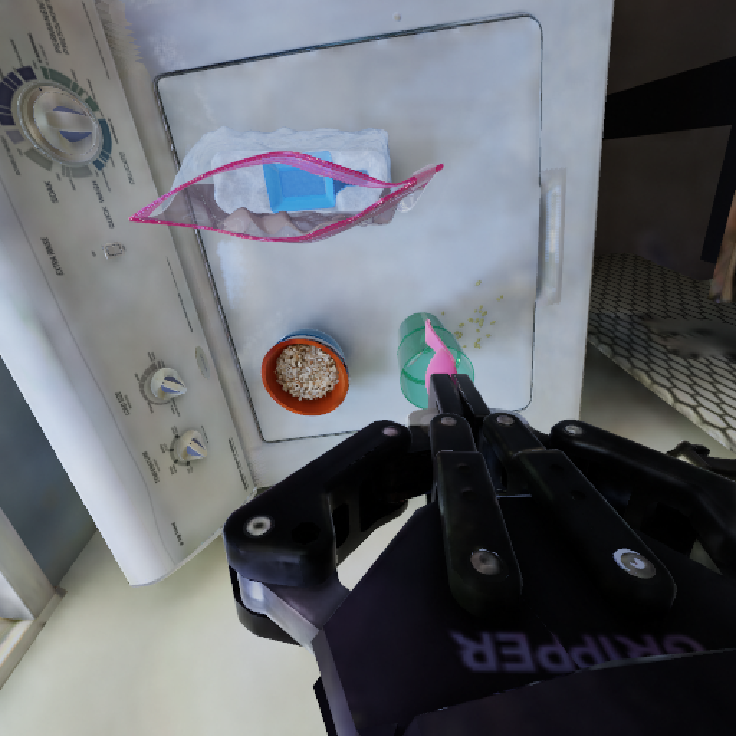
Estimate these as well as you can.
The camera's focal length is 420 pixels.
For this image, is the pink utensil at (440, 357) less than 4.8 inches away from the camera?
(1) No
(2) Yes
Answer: 1
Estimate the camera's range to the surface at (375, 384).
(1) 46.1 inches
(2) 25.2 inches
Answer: 2
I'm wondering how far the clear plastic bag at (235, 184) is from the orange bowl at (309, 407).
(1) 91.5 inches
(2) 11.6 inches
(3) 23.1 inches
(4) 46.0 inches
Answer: 2
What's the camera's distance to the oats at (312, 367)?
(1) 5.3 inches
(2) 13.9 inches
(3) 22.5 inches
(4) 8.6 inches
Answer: 3
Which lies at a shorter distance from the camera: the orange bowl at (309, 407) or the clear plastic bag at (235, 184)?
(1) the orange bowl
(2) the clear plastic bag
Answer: 2
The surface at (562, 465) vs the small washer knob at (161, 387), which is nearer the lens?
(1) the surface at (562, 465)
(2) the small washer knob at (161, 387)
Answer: 1
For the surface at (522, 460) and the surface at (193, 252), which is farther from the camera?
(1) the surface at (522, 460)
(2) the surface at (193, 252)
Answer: 2
